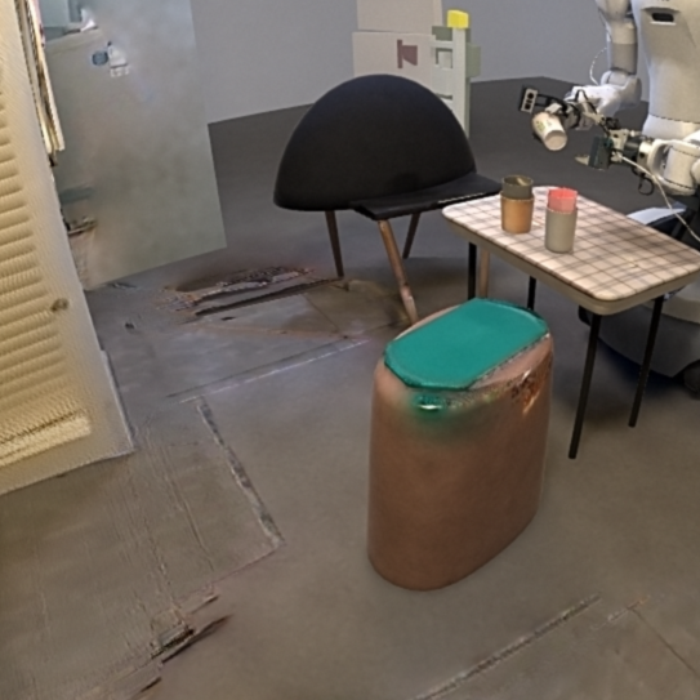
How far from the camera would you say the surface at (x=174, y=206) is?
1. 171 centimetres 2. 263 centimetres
2.
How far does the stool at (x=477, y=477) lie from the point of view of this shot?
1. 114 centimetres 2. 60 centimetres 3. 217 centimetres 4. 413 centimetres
1.
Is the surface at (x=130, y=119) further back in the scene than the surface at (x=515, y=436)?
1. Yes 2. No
1.
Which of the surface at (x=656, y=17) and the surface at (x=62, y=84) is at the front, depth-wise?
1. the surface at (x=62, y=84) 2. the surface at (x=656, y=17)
2.
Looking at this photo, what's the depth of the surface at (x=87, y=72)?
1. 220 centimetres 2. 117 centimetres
1.
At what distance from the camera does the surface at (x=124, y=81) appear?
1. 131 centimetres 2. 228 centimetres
2.
